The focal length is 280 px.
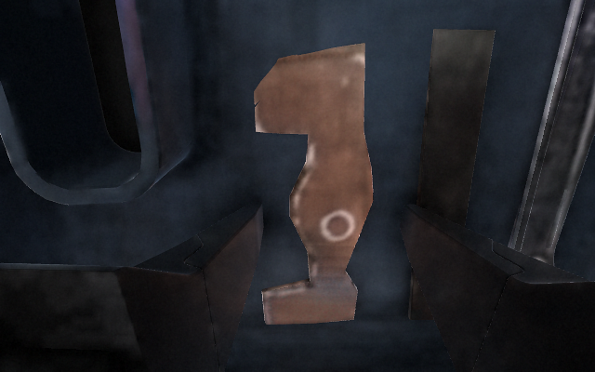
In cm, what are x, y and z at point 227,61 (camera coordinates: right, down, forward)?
(-2.2, -3.9, 8.9)

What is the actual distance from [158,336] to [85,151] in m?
0.064

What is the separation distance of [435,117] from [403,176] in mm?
23

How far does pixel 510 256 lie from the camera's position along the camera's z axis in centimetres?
6.6

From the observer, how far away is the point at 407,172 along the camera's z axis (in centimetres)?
10.6

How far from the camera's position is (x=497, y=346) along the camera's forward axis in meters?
0.061

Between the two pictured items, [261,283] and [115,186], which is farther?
[261,283]

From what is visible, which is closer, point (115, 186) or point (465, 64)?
point (115, 186)

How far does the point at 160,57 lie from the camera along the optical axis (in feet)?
0.215

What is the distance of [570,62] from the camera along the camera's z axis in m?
0.091

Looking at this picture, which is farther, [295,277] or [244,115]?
[295,277]

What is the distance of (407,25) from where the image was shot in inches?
3.45

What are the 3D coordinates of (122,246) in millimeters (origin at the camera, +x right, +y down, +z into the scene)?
(-69, 24, 111)

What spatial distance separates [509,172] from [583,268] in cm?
6.7

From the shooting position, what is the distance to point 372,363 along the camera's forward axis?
0.396 ft

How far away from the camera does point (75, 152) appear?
0.080 metres

